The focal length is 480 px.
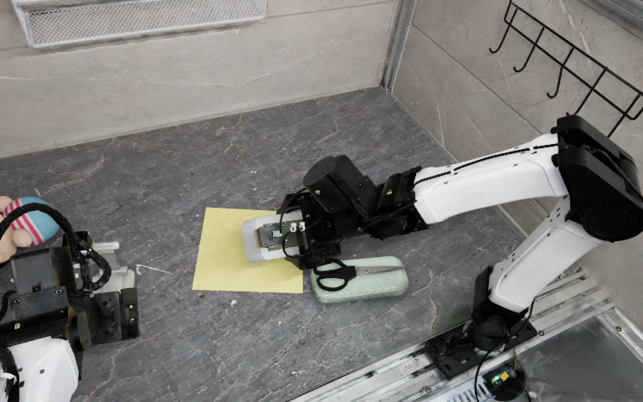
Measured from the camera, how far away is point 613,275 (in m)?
0.937

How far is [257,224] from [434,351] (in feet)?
1.204

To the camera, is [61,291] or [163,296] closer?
[61,291]

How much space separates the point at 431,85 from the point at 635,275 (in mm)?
659

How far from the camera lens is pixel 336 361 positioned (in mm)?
802

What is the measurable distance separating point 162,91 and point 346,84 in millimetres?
511

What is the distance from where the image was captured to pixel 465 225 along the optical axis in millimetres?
1045

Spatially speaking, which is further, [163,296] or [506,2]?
[506,2]

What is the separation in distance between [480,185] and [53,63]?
2.869 feet

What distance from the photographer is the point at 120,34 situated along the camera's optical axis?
0.869 metres

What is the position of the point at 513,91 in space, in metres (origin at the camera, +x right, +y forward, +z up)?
(0.418, 1.048, 0.238)

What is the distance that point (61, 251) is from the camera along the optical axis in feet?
1.778

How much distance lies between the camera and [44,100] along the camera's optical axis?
40.14 inches

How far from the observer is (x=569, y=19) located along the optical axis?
2.908 ft

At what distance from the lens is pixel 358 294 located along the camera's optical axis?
2.846 ft

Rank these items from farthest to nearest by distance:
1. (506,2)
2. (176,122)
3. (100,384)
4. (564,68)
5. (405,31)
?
(405,31) → (176,122) → (506,2) → (564,68) → (100,384)

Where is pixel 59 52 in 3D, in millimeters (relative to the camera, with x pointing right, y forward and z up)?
(-527, 967, 298)
